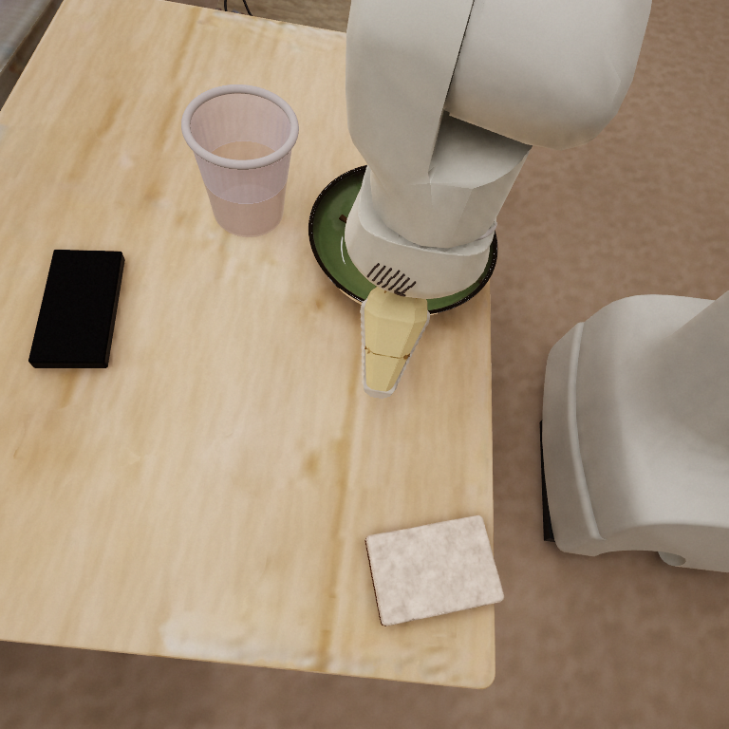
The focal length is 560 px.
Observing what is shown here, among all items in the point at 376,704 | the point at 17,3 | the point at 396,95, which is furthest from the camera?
the point at 17,3

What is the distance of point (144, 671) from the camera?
791 mm

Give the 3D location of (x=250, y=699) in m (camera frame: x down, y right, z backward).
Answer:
(0.472, -0.161, -0.792)

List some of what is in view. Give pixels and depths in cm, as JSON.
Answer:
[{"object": "flat rectangular slab", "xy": [454, 574], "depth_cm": 46.5}, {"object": "translucent plastic cup", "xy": [246, 177], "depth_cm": 51.8}]

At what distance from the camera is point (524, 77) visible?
217 mm

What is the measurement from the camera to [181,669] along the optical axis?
798 mm

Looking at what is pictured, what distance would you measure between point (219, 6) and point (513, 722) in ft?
5.571

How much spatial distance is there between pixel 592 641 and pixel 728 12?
1927 mm

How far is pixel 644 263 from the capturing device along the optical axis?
4.090 feet

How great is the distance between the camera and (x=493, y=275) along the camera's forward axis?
46.46 inches

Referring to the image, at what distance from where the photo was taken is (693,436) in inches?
27.68

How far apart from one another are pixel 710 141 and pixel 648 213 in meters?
0.354

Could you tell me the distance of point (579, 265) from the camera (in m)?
1.221

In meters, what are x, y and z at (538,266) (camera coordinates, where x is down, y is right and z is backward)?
(-0.211, 0.374, -1.206)

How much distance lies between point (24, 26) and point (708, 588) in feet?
5.431

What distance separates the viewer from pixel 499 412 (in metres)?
1.040

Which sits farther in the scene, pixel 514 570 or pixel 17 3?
pixel 17 3

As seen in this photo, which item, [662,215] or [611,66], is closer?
[611,66]
